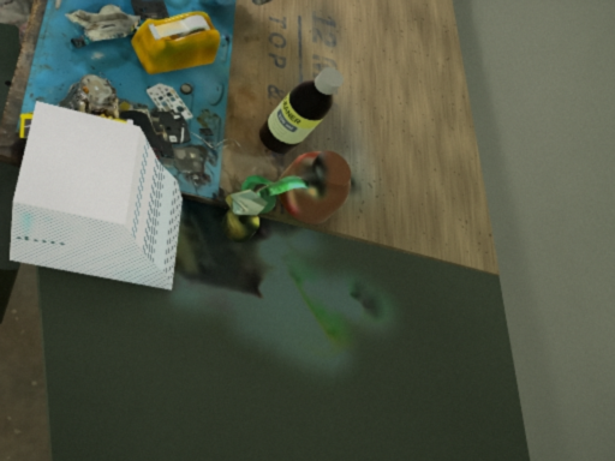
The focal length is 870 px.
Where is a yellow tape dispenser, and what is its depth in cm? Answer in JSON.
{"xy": [160, 36], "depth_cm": 109.9}
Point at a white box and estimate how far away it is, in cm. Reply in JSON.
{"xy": [117, 216], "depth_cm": 88.6}
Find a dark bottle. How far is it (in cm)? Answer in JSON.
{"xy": [297, 109], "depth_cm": 107.2}
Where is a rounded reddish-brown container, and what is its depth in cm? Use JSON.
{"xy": [334, 185], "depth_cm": 105.8}
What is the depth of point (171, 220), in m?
1.001
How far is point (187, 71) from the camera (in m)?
1.155
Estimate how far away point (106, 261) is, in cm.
94.3
